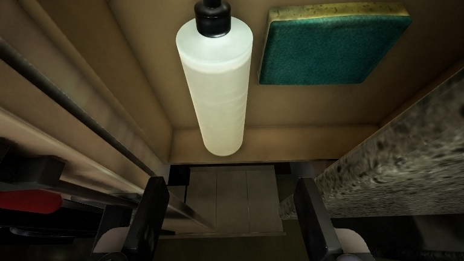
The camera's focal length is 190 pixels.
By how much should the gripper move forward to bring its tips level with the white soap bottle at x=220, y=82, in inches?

3 in.

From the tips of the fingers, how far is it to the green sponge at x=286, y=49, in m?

0.13 m.

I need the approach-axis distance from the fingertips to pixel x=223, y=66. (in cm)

6 cm.

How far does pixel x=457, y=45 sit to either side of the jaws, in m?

0.24 m right.

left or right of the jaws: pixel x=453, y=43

Right.

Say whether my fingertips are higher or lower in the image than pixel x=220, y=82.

Lower.

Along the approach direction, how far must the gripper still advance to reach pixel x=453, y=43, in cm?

14 cm.

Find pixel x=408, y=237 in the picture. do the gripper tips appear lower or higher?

Higher.

